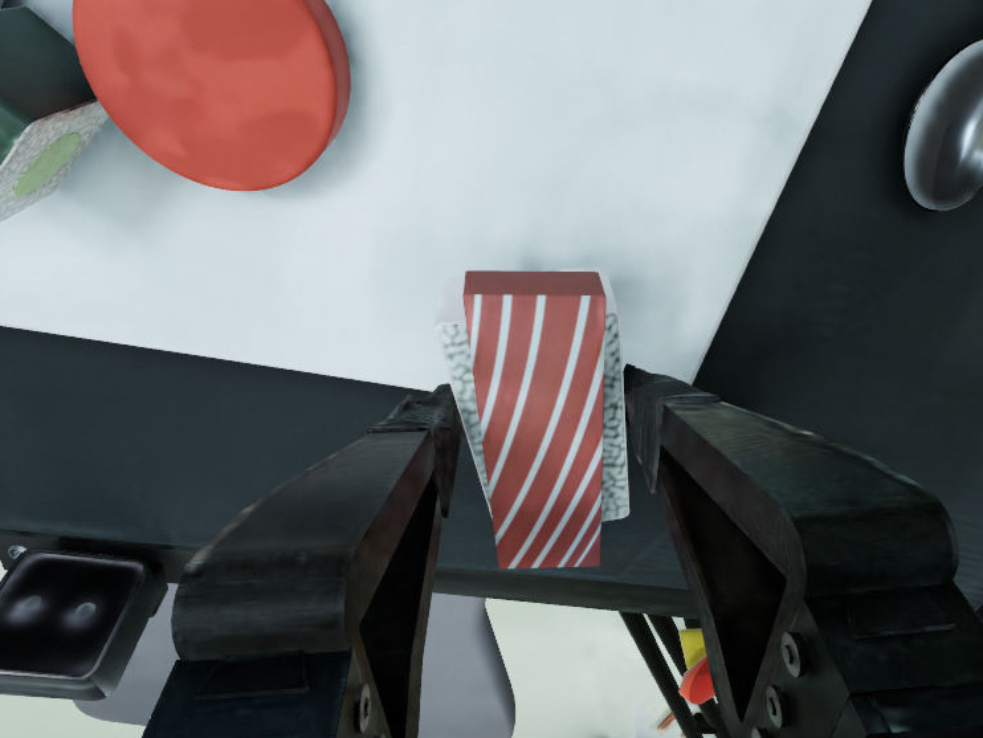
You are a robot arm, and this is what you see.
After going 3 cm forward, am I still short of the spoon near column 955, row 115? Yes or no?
Yes
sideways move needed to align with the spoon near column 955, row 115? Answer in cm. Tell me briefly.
Just about 11.6 cm to the right.
